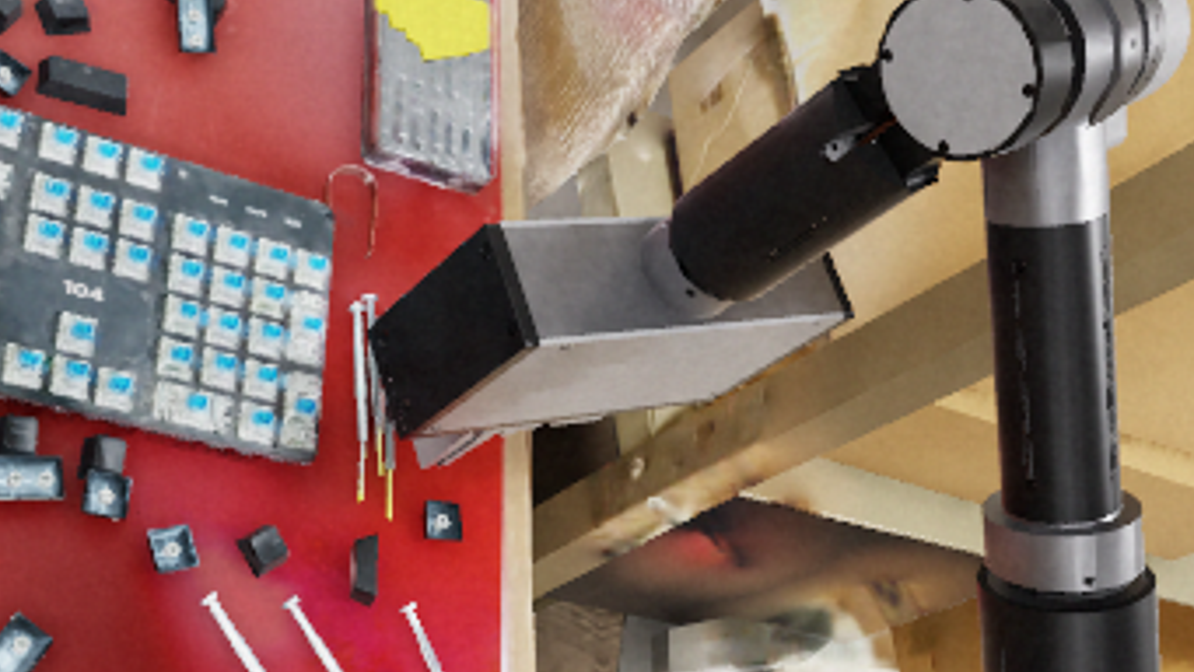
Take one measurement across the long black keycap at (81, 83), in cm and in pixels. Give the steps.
True size ≈ 3.9 cm
Edge pixels: (38, 72), (125, 95)
Size in the image = √((125 − 38)² + (95 − 72)²) = 90 px
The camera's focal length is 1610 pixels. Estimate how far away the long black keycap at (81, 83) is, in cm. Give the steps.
Distance from the camera = focal length × true size / size in the image = 1610 × 3.9 / 90 = 69.8 cm
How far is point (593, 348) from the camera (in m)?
0.523
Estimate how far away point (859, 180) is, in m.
0.466
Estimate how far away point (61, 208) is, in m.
0.664
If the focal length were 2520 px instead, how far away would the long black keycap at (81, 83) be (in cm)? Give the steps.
Distance from the camera = focal length × true size / size in the image = 2520 × 3.9 / 90 = 109.2 cm
